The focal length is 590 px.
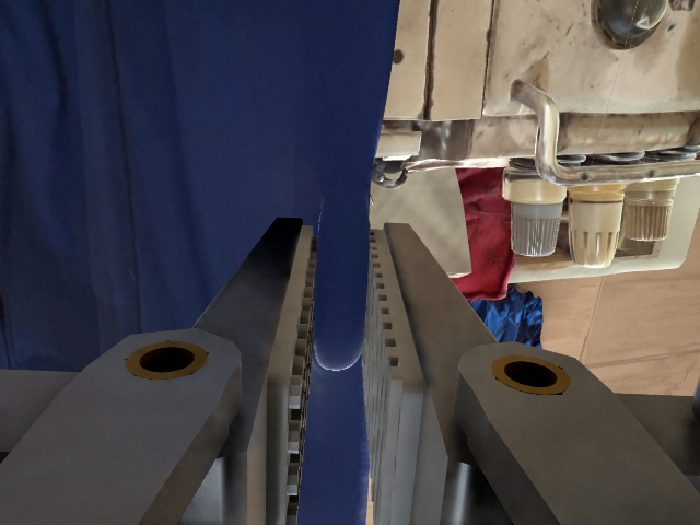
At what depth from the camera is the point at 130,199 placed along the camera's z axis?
187 mm

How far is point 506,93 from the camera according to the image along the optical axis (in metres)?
0.183

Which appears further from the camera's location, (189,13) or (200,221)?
(200,221)

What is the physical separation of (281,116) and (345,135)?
0.071 feet

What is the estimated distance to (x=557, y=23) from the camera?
18.2cm

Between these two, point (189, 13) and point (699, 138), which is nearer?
point (189, 13)

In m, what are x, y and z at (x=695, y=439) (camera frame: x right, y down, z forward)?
(0.027, 0.014, 0.046)

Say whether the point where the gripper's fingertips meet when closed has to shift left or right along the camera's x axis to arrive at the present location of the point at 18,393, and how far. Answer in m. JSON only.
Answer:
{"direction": "left", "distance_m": 0.025}

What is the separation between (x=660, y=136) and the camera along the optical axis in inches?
8.77

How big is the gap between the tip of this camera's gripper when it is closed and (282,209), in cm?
2.8

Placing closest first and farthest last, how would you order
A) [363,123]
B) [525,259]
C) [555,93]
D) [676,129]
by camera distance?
[363,123] < [555,93] < [676,129] < [525,259]

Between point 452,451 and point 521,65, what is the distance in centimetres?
16.4

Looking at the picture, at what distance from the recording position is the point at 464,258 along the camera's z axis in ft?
1.138

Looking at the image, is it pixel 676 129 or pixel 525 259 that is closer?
pixel 676 129

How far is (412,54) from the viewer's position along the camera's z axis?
16.6 cm

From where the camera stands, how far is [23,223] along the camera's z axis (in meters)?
0.233

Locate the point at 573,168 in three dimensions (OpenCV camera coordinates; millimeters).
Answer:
(69, -29, 180)

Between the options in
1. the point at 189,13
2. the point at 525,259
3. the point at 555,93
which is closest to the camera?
the point at 189,13

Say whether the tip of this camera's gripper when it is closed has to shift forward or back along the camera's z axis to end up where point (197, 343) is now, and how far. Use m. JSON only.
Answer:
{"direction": "back", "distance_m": 0.059}

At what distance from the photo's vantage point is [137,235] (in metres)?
0.190

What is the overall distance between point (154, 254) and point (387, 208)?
0.173 meters

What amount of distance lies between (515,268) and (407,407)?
44.1 cm

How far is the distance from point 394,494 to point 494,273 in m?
0.416

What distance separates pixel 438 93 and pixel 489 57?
2.1 centimetres

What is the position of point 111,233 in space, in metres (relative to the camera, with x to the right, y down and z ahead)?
(-0.083, -0.010, 0.204)

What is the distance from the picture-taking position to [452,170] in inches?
13.96

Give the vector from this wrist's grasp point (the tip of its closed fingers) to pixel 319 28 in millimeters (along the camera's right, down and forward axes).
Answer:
(-4, -49, 5)
